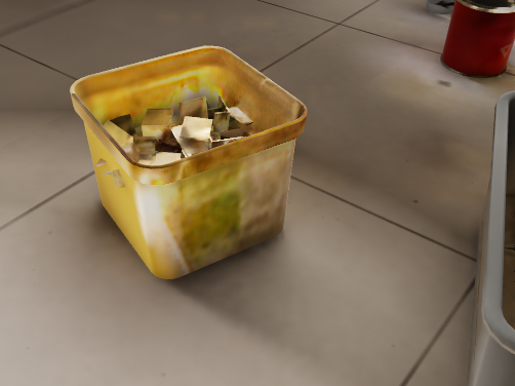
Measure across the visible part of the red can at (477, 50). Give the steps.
Actual size: about 6.9 cm
Endpoints: (471, 76), (488, 12)
Size in pixels = sqrt((488 - 471)^2 + (76 - 12)^2) = 66 px
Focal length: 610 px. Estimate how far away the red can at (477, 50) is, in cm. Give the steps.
Depth = focal length * actual size / size in pixels = 610 * 6.9 / 66 = 63.8 cm
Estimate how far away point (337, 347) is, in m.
0.385
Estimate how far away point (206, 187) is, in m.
0.393
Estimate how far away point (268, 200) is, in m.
0.434
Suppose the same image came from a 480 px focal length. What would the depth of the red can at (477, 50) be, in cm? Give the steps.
Depth = focal length * actual size / size in pixels = 480 * 6.9 / 66 = 50.2 cm
